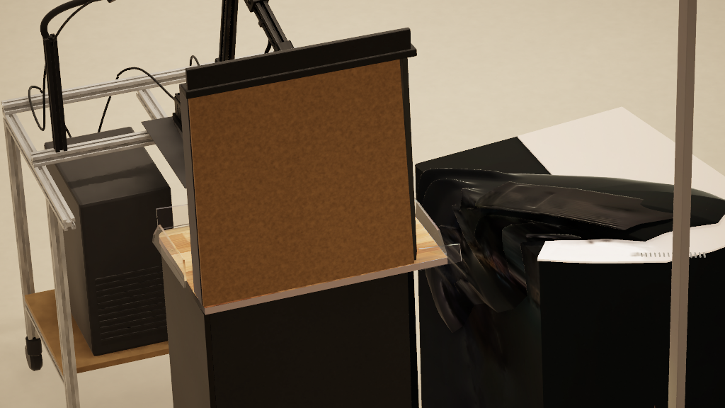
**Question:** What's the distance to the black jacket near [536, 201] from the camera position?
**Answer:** 4.42 metres

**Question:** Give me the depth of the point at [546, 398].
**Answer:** 4.46 metres

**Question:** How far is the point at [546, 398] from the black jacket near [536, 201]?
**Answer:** 0.32 metres

